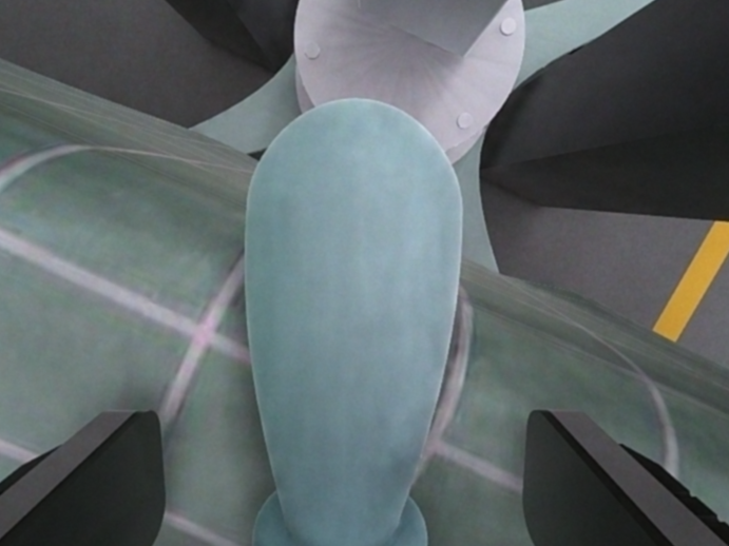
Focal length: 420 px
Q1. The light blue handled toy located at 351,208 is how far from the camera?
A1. 1.8 inches

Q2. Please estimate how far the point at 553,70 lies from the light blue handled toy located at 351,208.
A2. 23.9 inches

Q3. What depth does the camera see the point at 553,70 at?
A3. 21.3 inches

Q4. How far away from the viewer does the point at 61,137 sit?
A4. 3.8 inches

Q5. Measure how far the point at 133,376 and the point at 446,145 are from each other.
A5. 16.6 inches

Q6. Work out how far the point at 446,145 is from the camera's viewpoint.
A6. 17.6 inches

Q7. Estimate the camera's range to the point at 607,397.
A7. 3.7 inches

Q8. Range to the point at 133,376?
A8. 3.1 inches

